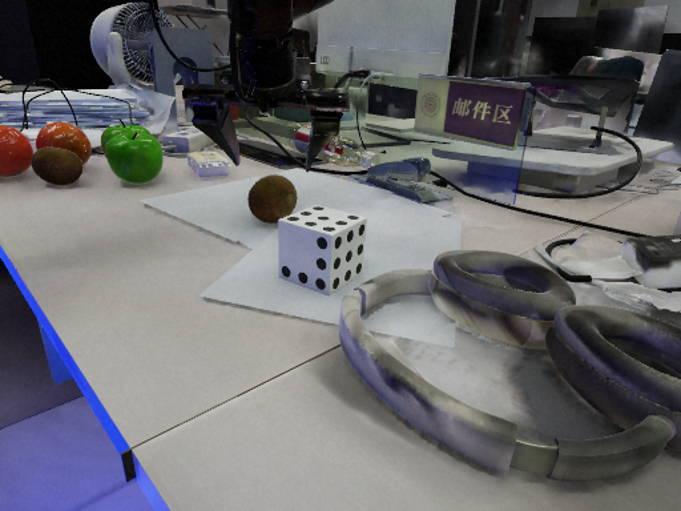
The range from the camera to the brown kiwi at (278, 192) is 21.4 inches.
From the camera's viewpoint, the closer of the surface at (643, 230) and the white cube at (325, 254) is the white cube at (325, 254).
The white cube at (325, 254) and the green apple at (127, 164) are 17.2 inches apart.
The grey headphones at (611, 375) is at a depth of 10.6 inches.
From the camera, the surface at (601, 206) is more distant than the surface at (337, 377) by 15.5 inches.
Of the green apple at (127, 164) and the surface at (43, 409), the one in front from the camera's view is the green apple at (127, 164).
